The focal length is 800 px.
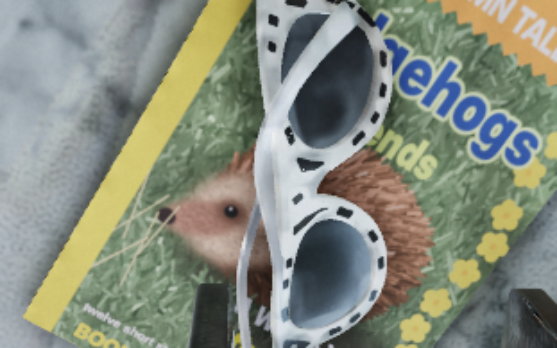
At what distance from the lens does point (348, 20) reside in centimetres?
22.2

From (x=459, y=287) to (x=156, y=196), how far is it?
0.360 feet

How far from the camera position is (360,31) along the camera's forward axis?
0.250 m

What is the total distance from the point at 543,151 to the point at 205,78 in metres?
0.114

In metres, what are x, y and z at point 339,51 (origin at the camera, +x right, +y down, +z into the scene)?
(0.018, -0.037, 0.246)

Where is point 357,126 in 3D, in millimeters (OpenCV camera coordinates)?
(24, -14, 247)

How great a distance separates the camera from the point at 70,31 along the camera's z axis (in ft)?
0.840

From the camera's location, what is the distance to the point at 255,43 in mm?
252

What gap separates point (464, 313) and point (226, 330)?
0.173 metres

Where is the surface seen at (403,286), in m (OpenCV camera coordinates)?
(0.044, 0.039, 0.278)

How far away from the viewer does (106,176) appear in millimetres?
261

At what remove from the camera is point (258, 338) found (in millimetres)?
280

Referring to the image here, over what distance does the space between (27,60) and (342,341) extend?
0.470 feet

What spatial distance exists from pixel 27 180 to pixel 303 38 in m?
0.105

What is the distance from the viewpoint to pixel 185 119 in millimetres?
257

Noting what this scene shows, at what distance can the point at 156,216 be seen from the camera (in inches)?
10.45

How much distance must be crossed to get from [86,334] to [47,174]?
0.188 feet

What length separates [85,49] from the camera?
25.8cm
